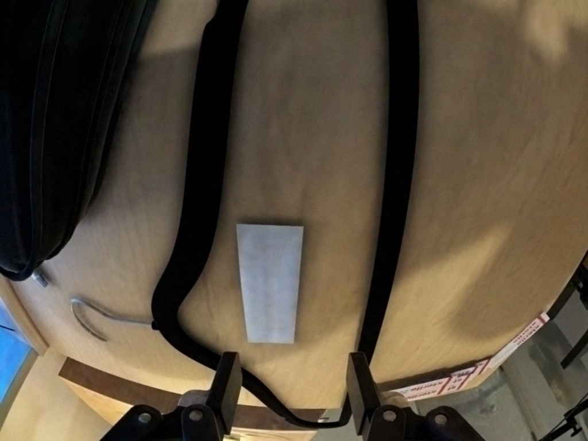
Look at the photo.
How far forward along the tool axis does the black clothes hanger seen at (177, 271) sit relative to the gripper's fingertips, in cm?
roughly 1.3 cm

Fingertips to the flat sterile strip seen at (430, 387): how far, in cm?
roughly 17.6 cm

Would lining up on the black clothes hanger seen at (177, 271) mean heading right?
no

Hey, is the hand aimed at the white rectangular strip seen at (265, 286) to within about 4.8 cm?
yes

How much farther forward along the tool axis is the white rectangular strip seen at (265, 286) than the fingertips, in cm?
roughly 2.0 cm

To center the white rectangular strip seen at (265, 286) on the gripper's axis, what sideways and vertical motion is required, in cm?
left: 1.4 cm, then up: 3.4 cm

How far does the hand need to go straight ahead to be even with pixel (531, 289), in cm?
roughly 3.8 cm

